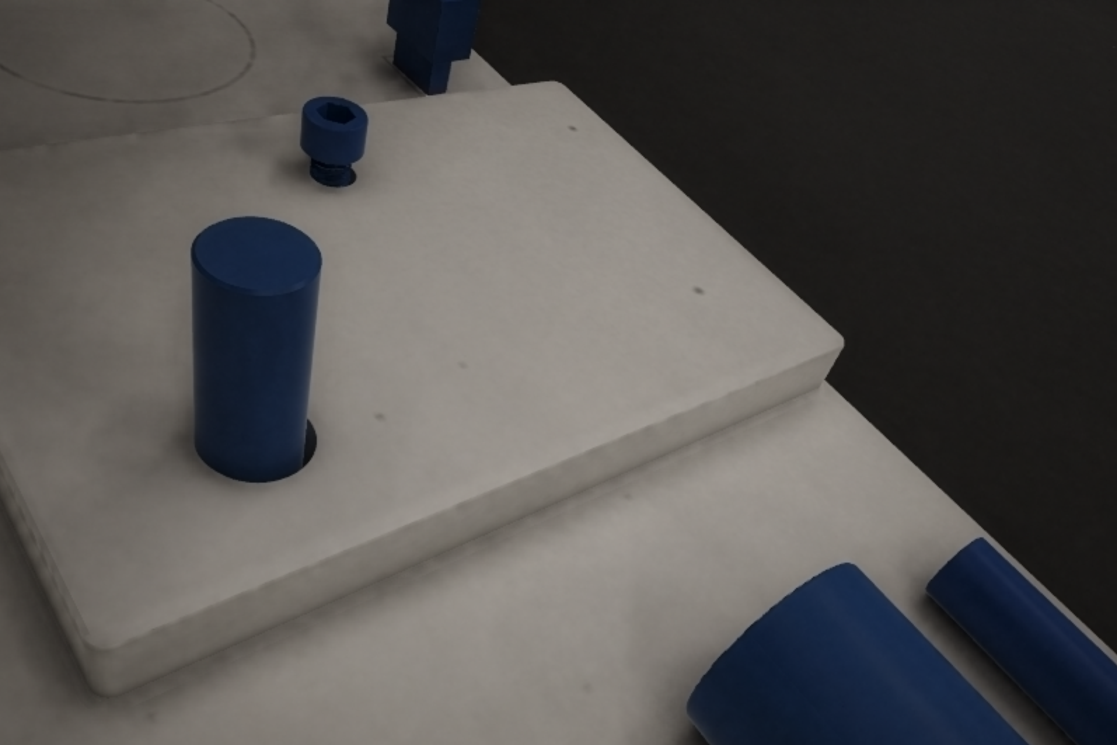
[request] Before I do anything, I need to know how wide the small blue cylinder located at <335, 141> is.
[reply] 1.2 centimeters
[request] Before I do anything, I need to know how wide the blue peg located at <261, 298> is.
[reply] 1.5 centimeters
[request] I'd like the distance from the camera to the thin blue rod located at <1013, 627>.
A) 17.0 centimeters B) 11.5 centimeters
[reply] A)
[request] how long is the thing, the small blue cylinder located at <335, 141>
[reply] 1.7 centimeters
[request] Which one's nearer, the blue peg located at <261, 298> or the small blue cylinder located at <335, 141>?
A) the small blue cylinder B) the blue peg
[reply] B)
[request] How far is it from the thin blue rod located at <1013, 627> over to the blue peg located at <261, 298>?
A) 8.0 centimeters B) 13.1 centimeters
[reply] B)
